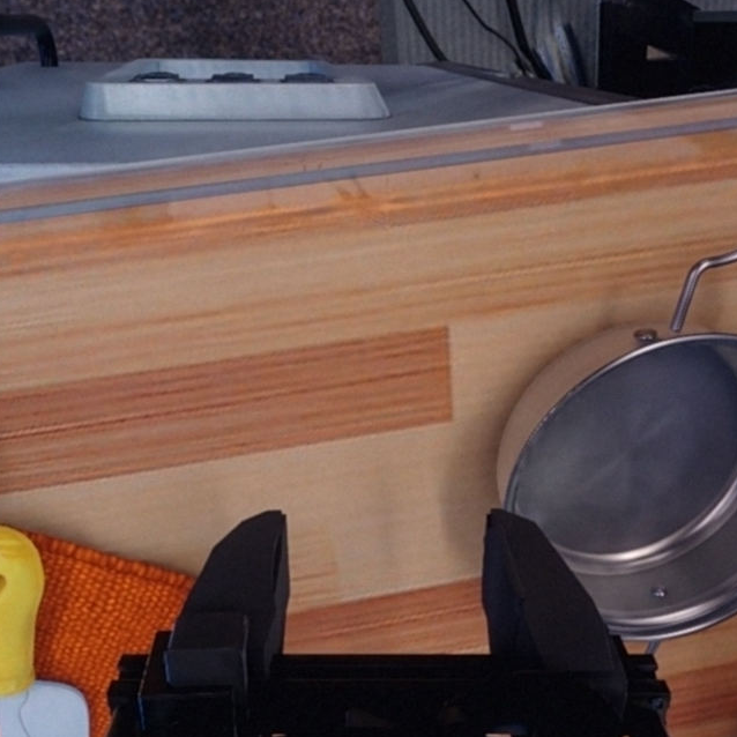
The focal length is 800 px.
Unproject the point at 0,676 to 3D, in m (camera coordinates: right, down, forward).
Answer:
(-0.102, 0.085, 0.223)

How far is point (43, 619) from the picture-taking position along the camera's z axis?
230mm

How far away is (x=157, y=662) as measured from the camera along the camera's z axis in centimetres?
14.1

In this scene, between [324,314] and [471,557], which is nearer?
[324,314]

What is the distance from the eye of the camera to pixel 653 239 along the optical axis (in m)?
0.22

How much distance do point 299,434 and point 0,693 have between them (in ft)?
0.36

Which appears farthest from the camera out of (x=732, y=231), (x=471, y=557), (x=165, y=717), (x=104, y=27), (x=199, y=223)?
(x=104, y=27)

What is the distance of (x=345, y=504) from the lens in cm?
23.9

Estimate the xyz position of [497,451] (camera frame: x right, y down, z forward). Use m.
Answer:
(0.038, 0.025, 0.240)

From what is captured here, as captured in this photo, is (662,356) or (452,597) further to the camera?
(452,597)

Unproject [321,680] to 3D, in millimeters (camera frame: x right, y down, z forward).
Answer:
(-8, 56, 143)

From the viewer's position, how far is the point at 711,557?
25.2 cm

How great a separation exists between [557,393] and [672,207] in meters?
0.06

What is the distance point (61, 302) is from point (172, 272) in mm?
29

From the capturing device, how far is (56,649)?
23.4cm

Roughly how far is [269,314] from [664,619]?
14.9 centimetres

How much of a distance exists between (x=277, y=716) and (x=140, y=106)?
0.21 metres

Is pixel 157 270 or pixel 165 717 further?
pixel 157 270

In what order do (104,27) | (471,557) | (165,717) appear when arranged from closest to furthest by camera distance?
(165,717)
(471,557)
(104,27)

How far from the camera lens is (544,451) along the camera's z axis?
24.0 cm

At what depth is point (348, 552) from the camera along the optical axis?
0.807 ft

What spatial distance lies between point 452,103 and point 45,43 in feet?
1.09

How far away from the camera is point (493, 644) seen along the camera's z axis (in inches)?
6.62
